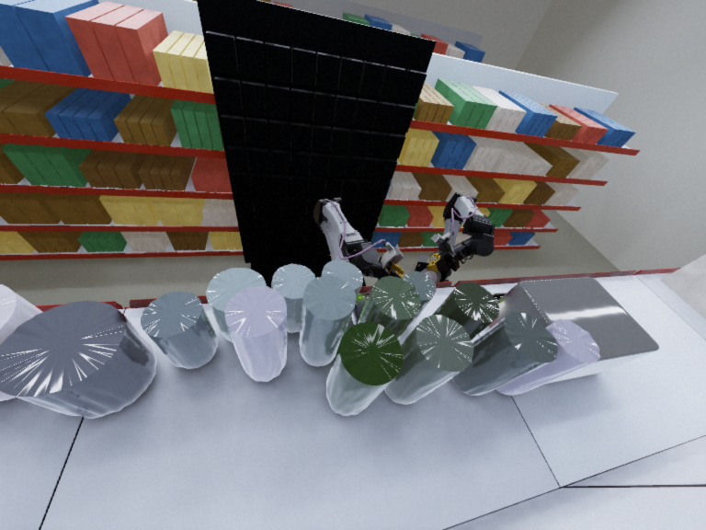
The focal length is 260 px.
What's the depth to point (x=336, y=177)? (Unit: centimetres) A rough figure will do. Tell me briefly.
I'd estimate 193 cm.
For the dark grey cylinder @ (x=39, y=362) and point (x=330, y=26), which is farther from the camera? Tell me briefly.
point (x=330, y=26)
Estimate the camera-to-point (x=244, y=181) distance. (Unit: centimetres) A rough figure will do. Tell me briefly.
The camera is 177 cm from point (x=244, y=181).
